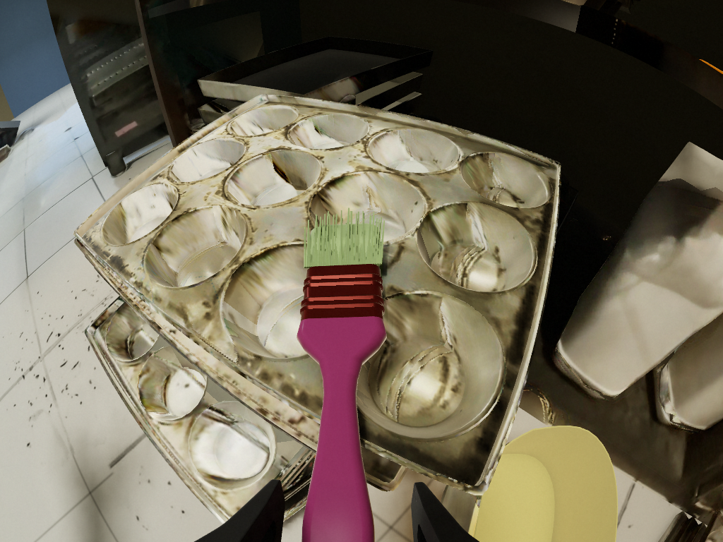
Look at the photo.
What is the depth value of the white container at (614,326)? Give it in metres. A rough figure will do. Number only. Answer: 0.29
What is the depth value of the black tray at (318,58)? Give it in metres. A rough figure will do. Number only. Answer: 0.65
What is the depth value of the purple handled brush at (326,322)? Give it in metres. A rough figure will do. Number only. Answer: 0.14
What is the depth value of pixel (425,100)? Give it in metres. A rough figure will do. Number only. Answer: 0.73
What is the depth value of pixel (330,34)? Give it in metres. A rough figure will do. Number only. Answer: 0.76
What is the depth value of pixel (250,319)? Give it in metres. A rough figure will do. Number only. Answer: 0.19
